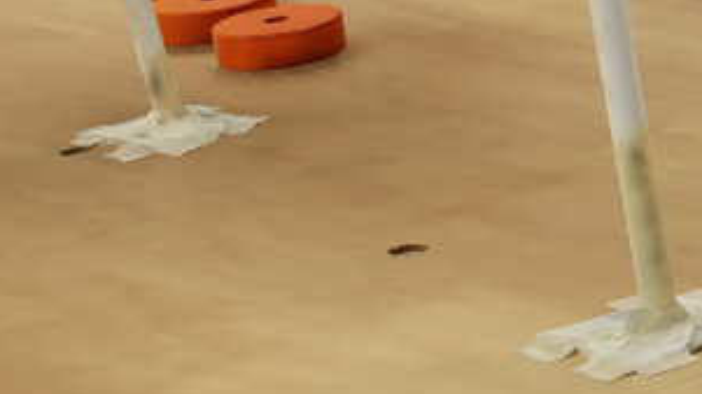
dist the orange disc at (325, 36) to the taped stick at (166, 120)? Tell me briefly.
Around 7.3 centimeters.

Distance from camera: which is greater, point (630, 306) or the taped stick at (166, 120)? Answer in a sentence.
My answer is the taped stick at (166, 120).

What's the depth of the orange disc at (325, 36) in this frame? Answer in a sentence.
That's 103.0 centimeters.

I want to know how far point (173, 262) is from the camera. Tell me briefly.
Somewhere near 85.6 centimeters.

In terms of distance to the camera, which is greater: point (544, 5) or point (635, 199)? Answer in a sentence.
It would be point (544, 5).

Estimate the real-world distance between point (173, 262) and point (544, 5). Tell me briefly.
About 23.5 centimeters, straight-line.

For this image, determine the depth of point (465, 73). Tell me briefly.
99.4 centimeters.

